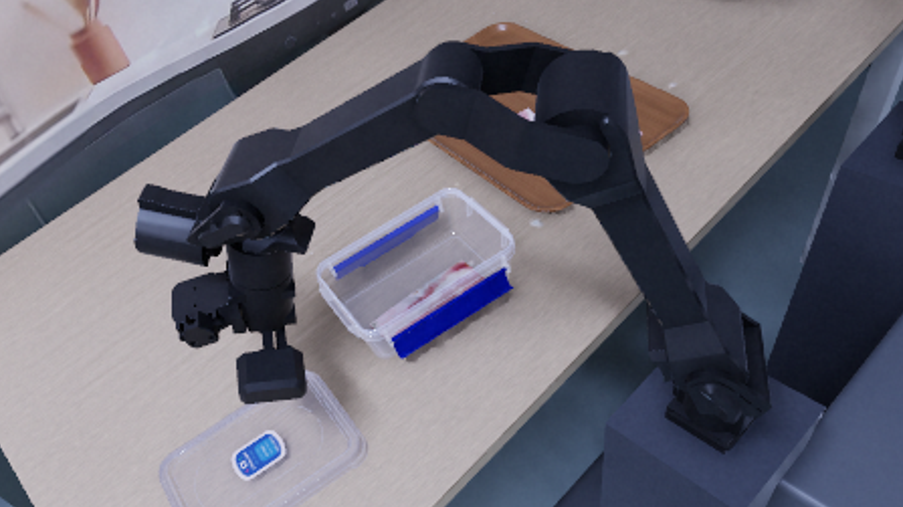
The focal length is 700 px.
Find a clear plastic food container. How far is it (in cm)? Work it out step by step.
Location: (394, 247)
Opposite edges: (343, 322), (500, 222)
Span in the image = √((500 − 343)² + (322 − 222)²) = 186 px
Real span ≈ 21.3 cm
Depth = focal length × real span ÷ span in the image = 700 × 21.3 ÷ 186 = 80.2 cm
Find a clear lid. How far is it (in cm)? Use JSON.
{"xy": [310, 439], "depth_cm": 75.2}
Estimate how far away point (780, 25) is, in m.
1.002
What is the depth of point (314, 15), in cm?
124.9
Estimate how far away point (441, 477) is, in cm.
70.2
